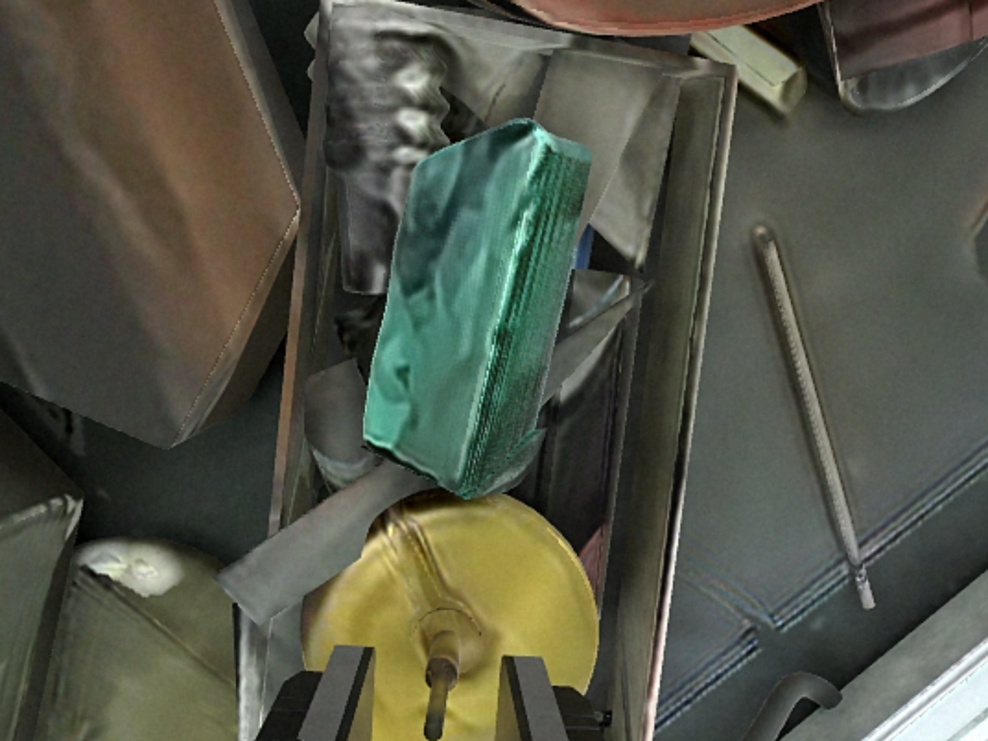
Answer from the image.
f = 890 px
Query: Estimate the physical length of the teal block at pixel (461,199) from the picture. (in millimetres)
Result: The estimated length of the teal block at pixel (461,199) is 60 millimetres.
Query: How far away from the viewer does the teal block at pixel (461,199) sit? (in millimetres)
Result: Seen from the camera, the teal block at pixel (461,199) lies at a depth of 146 millimetres.
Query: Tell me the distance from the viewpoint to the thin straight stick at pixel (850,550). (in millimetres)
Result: The z-distance from the camera to the thin straight stick at pixel (850,550) is 228 millimetres.
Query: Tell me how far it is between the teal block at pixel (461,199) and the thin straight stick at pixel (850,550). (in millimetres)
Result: The actual distance between the teal block at pixel (461,199) and the thin straight stick at pixel (850,550) is close to 145 millimetres.
